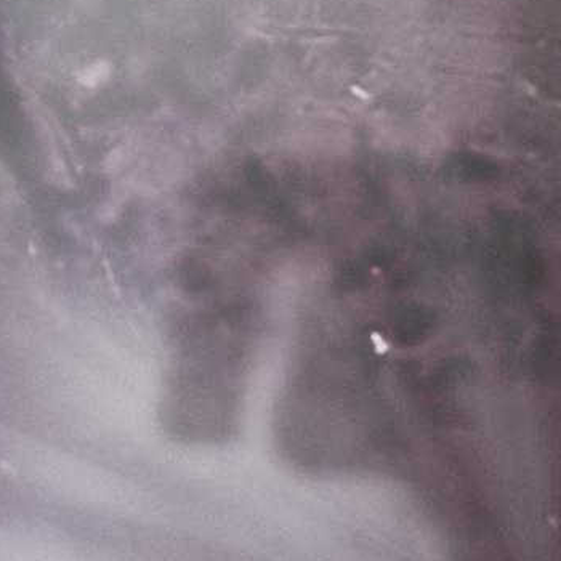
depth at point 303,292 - 9 in
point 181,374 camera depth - 9 in
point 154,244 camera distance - 9 in
